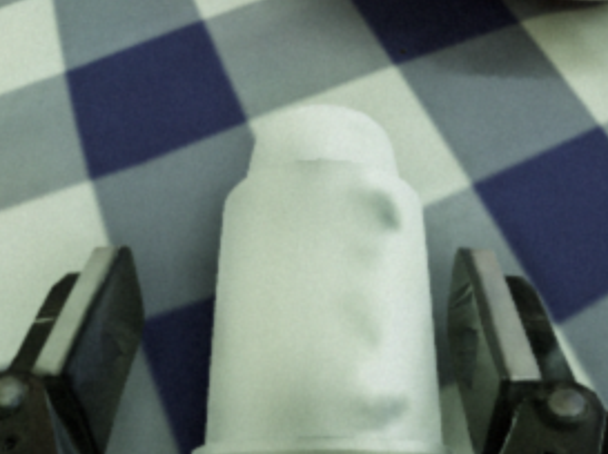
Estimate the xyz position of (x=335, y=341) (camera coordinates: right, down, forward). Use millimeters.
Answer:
(5, 17, 95)

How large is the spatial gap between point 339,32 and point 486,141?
0.053m

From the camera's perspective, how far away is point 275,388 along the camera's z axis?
3.65 inches

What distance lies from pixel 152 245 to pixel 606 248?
11.0 centimetres

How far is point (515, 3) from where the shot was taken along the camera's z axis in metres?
0.181

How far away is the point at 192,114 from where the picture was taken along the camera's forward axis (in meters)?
0.165

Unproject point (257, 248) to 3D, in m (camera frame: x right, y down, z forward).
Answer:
(-0.008, 0.004, 0.107)

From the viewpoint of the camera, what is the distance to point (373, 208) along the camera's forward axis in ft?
0.356

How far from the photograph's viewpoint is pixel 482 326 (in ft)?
0.317

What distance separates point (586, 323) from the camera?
13.6 centimetres

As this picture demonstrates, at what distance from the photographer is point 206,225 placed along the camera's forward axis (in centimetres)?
15.0

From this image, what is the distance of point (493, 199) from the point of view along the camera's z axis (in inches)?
5.95

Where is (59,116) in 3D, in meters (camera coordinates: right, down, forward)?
(-0.068, -0.030, 0.167)

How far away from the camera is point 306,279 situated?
0.100 meters
